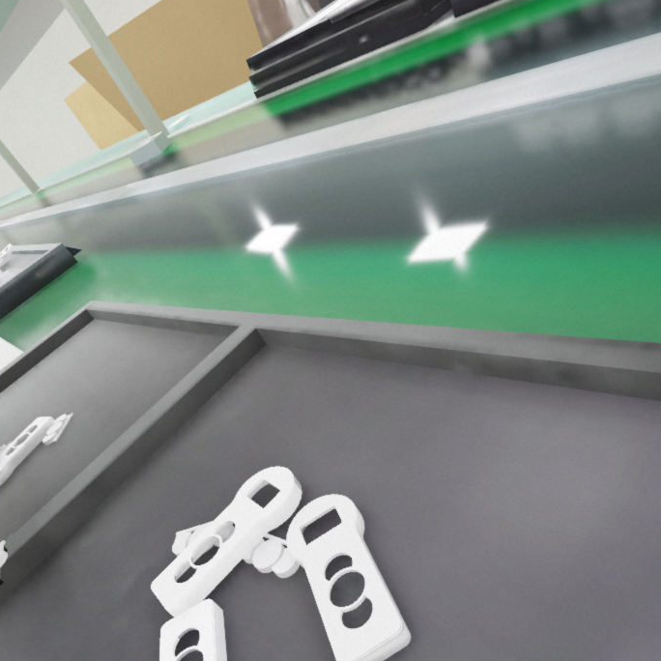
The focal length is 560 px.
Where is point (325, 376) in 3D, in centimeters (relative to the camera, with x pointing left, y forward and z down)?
(0.2, 24.8, 2.1)

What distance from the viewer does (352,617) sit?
14.3cm

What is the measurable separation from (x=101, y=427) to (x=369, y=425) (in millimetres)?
182

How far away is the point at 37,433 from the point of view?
0.340 m

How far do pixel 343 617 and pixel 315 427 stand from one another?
86 millimetres

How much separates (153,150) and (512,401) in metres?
1.504

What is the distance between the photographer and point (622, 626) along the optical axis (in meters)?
0.111

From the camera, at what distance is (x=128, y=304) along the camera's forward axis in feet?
1.481

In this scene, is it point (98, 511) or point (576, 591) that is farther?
point (98, 511)

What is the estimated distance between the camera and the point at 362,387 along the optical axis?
0.228 metres

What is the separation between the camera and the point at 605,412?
0.160 metres

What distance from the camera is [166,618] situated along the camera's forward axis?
17.3 centimetres

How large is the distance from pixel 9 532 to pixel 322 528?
183 millimetres

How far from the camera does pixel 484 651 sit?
0.120m

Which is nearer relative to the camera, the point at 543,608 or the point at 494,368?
the point at 543,608

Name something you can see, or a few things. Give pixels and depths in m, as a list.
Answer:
- white perforated slab (245,531): 0.176 m
- small white triple disc (277,559): 0.169 m

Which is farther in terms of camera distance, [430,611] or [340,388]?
[340,388]

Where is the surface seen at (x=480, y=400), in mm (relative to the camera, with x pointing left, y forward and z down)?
(-51, 189, 25)
